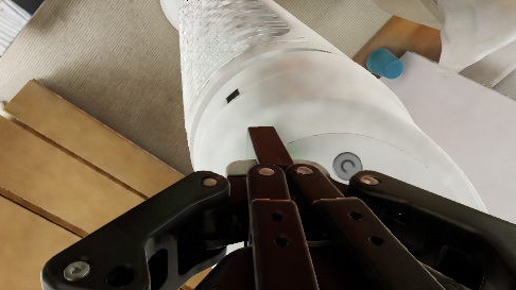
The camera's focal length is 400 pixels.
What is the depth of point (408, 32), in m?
1.114
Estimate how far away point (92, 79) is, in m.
1.122
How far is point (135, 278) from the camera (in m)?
0.080
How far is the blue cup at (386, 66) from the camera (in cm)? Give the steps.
True size ≈ 9.8 cm
Opposite edges: (371, 54), (398, 76)
Apparent size = sqrt((398 - 371)^2 + (76 - 54)^2) = 35 px
Depth = focal length * true size / apparent size = 400 * 9.8 / 35 = 112.0 cm
